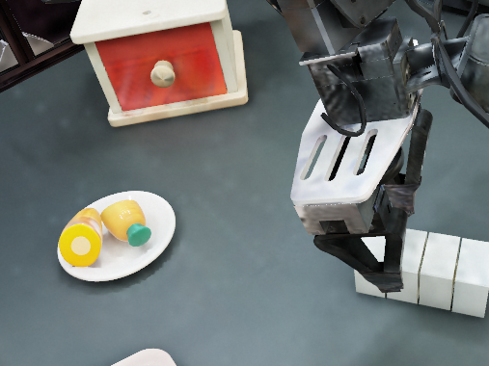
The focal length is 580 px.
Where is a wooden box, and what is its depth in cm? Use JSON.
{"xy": [128, 38], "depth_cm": 56.1}
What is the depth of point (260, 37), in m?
0.728
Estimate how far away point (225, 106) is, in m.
0.619
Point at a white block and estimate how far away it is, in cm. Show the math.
Position in the image: (436, 274)
Edges: (432, 307), (444, 235)
Apparent size = √((444 - 432)² + (307 - 235)²) = 73 px
Physical size ≈ 5.1 cm
Distance = focal length × physical size / apparent size = 580 × 5.1 / 73 = 40.5 cm
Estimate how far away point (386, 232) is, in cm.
30.9
